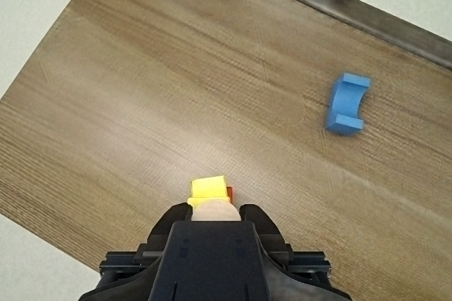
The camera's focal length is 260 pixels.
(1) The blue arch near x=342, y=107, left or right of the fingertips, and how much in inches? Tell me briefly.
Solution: 5.7 inches right, roughly.
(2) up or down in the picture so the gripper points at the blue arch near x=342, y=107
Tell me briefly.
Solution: It's up.
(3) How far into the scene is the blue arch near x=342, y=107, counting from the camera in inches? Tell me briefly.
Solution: That's 12.1 inches.
